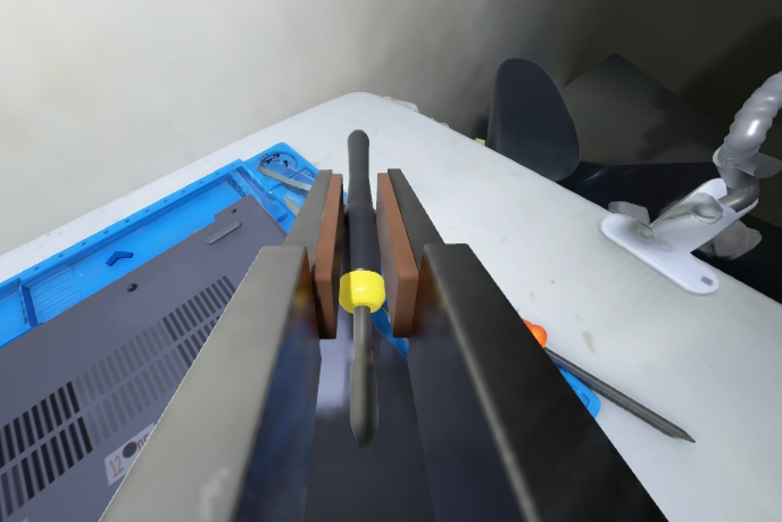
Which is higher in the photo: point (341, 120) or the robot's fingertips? point (341, 120)
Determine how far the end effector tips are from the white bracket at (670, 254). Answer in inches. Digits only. 9.8
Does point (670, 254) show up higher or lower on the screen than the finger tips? lower
